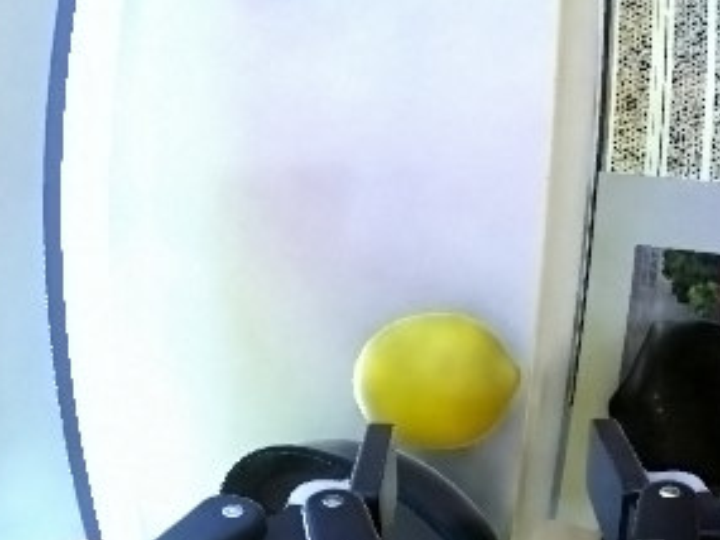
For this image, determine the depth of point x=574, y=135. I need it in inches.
14.2 inches
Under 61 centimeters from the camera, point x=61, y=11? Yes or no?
Yes
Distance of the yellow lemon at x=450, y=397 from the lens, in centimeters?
23.8 centimeters
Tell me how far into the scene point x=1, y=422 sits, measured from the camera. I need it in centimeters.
42.8 centimeters
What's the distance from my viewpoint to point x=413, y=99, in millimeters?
292 millimeters
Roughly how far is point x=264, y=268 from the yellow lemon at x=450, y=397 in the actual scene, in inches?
6.8 inches
